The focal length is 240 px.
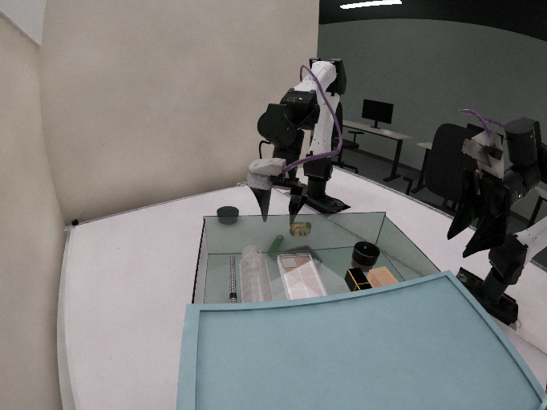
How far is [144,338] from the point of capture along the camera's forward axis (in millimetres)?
304

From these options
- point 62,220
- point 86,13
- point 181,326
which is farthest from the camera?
point 62,220

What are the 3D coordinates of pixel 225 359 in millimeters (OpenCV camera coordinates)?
(-36, 121, 158)

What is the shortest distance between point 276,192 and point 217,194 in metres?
0.207

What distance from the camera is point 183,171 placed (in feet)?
2.575

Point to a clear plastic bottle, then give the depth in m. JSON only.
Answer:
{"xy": [257, 282], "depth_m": 0.284}

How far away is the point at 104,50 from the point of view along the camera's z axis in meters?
0.464

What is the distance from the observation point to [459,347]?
0.156 meters

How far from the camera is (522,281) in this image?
0.410 meters

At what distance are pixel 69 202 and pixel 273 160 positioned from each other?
2.193 ft

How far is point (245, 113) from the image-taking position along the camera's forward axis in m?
0.841

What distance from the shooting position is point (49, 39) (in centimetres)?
33.6

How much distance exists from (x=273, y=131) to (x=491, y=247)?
419mm

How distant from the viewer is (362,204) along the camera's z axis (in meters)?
0.805

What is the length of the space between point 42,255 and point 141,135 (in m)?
0.461

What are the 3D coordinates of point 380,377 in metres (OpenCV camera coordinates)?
(0.087, 0.137, 0.144)

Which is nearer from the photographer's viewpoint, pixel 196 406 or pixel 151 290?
pixel 196 406

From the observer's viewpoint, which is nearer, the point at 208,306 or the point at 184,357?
the point at 184,357
